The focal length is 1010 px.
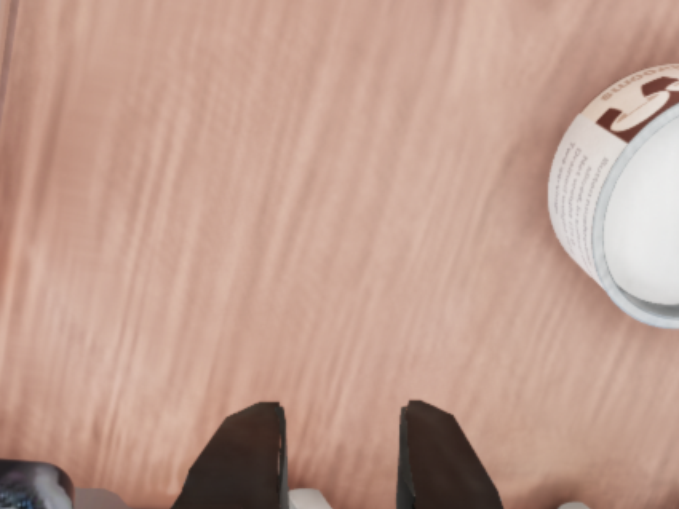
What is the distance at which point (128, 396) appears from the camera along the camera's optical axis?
28.6 centimetres

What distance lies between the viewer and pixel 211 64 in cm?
25.5

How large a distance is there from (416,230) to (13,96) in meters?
0.111

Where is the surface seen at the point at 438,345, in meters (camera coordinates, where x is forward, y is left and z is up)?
(0.299, -0.030, -0.027)

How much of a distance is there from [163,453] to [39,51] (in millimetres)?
119

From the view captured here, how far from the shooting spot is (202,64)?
25.5cm

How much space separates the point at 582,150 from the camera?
0.269 m

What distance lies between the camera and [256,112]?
262 millimetres

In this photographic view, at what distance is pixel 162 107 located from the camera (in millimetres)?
257

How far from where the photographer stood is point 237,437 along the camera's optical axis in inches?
7.05

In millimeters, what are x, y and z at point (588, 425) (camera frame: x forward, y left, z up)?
(322, -81, -56)

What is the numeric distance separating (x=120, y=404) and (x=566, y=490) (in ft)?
0.491

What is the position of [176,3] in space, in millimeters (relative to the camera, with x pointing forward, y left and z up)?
(248, 39, 60)

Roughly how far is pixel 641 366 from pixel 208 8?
0.567ft

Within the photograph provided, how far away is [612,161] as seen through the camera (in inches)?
10.00

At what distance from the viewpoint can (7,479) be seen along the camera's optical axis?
0.258 metres
